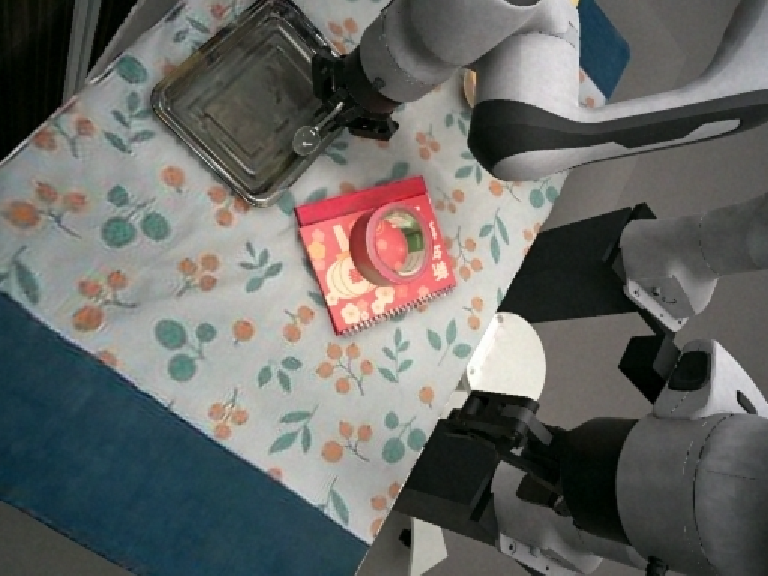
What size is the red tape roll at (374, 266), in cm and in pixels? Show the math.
Real size ≈ 10.8 cm
Edges: (391, 202), (391, 286)
Apparent size = 286 - 202 = 84 px
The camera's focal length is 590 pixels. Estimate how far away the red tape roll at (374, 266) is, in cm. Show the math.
Distance from the camera = focal length · real size / apparent size = 590 · 10.8 / 84 = 75.9 cm
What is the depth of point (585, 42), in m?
1.113
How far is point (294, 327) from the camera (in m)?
0.741
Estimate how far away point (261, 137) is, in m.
0.750
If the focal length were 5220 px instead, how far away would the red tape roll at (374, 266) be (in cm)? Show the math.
Distance from the camera = focal length · real size / apparent size = 5220 · 10.8 / 84 = 671.1 cm
